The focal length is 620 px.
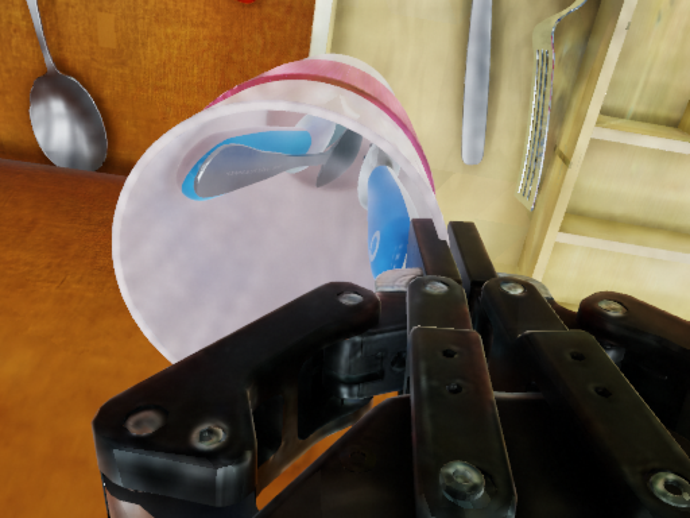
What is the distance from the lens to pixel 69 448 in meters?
0.33

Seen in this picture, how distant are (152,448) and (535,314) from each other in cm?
7.3

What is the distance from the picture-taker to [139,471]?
83mm

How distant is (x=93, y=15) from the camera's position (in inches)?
18.15

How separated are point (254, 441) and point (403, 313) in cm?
5.2

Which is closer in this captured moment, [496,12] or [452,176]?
[496,12]

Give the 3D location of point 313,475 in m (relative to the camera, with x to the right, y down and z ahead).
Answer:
(-0.004, 0.029, 0.082)

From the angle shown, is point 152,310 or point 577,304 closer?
point 152,310

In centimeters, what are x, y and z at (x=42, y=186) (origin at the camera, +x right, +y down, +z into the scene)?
(-22.6, -5.4, 46.0)

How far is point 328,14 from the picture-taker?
310 millimetres

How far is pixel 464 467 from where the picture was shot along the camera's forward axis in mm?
74

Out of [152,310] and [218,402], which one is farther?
[152,310]

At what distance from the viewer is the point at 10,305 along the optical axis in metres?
0.37

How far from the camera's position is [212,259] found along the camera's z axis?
0.22 metres

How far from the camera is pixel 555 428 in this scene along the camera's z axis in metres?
0.09

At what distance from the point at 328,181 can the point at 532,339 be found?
0.18 metres

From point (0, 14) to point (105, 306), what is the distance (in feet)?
0.84
